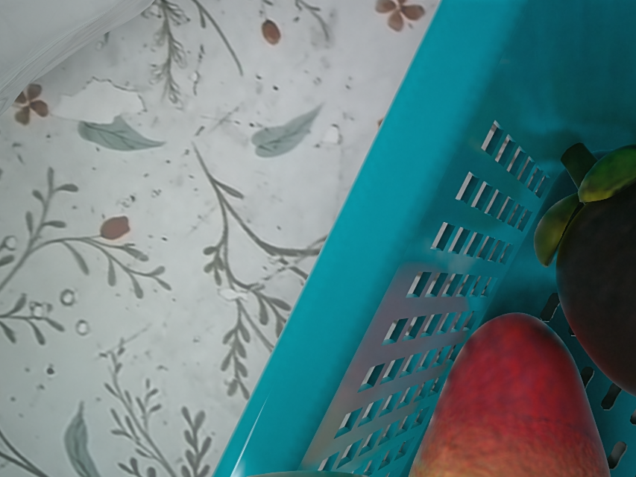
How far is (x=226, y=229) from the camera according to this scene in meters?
0.25

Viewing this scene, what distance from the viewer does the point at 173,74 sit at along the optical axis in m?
0.25

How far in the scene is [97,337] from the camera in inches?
10.34

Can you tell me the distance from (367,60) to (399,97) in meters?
0.11

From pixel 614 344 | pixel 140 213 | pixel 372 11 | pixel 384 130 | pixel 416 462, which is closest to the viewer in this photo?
pixel 384 130

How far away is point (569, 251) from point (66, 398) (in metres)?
0.18

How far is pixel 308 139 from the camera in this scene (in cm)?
24.3

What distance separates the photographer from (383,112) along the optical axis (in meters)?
0.24

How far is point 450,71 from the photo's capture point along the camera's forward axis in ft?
0.41

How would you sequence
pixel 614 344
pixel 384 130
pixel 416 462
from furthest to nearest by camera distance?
pixel 416 462, pixel 614 344, pixel 384 130

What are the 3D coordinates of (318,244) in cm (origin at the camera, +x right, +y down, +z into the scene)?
(0.0, 0.2, 24.4)

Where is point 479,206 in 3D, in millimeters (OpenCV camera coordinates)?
(35, -7, 164)

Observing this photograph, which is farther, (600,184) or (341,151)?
(341,151)

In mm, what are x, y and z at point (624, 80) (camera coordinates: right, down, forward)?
(70, -36, 173)

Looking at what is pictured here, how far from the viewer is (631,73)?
169 mm

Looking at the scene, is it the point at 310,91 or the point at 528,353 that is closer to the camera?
the point at 528,353

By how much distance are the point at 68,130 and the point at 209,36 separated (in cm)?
6.0

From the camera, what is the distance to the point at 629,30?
0.15m

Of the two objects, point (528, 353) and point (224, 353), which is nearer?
point (528, 353)

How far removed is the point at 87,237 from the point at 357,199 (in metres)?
0.16

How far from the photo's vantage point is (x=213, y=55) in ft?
0.82

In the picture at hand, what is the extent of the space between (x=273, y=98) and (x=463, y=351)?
0.10 metres

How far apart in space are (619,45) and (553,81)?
1.5 cm
